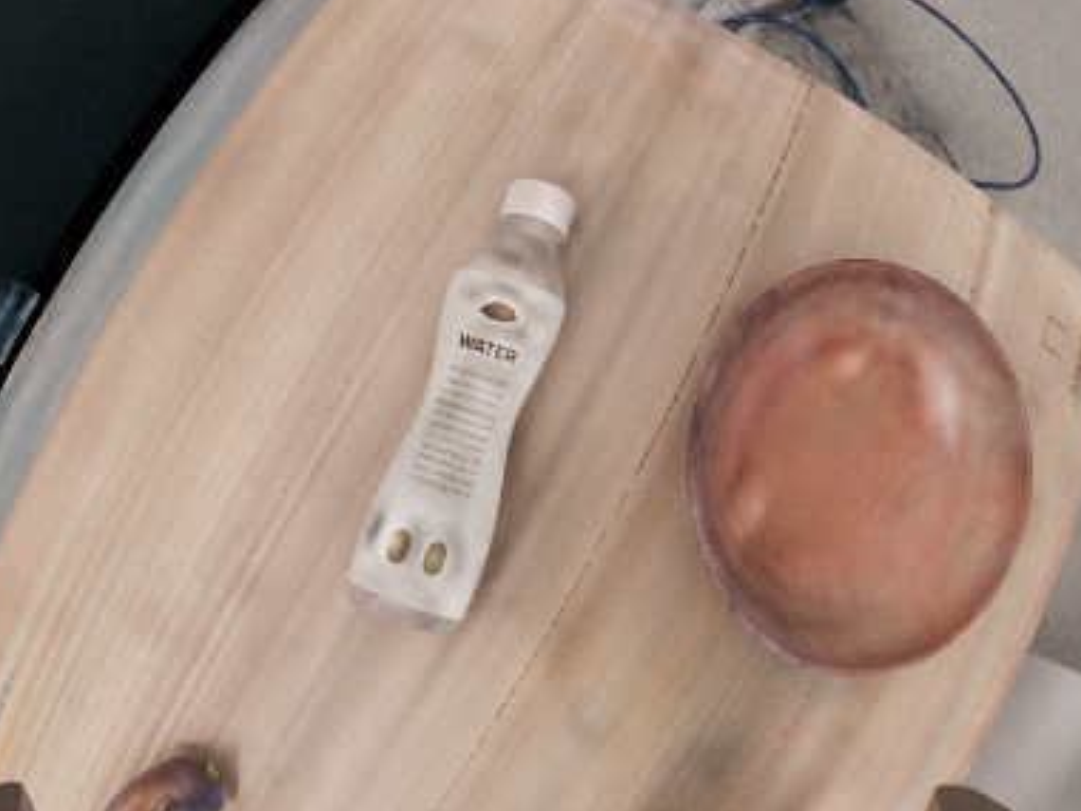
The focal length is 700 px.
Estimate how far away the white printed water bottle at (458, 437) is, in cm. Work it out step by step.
Actual size ~ 19.4 cm
Edge pixels: (397, 622), (531, 219)
Size in the image = sqrt((531 - 397)**2 + (622 - 219)**2) = 425 px
Distance from the camera = focal length * actual size / size in the image = 700 * 19.4 / 425 = 32.0 cm
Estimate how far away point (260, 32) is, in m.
0.432
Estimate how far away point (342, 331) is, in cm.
36.4
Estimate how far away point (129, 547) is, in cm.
34.7
